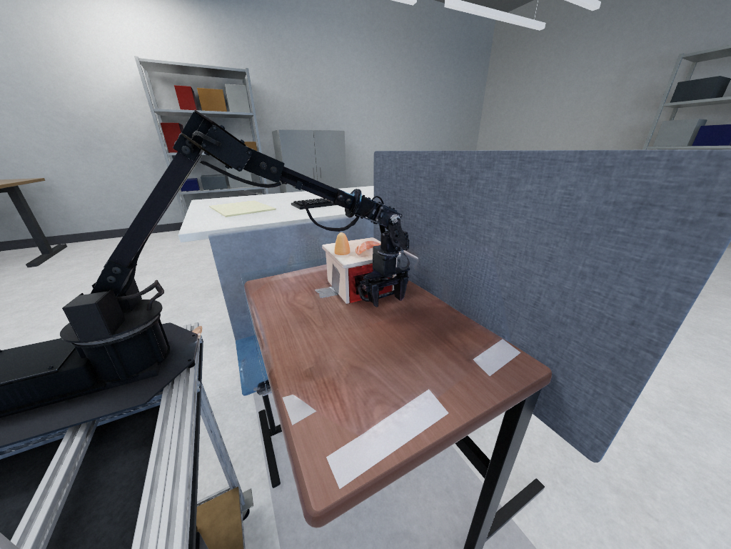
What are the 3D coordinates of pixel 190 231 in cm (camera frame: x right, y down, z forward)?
(-58.2, -14.3, 88.6)

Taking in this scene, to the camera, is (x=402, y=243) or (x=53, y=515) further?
(x=402, y=243)

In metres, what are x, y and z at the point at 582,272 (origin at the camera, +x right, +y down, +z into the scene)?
(0.290, -0.002, 0.357)

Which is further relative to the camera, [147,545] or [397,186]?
[397,186]

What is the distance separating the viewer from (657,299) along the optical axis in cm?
29.7

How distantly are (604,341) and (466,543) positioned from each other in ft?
2.067

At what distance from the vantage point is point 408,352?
45.4cm

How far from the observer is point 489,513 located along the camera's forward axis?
1.841 ft

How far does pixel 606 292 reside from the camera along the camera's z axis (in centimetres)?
33.7

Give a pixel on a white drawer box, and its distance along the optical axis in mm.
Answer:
[343,261], 565 mm

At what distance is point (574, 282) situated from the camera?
1.206 ft

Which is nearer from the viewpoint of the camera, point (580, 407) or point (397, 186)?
point (580, 407)

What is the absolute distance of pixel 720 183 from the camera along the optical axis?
244mm

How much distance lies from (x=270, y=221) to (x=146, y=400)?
2.435ft

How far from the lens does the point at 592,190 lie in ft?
1.079

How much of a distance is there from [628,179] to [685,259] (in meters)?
0.100

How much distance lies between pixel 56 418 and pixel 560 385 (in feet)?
2.223

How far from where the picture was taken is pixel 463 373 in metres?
0.410
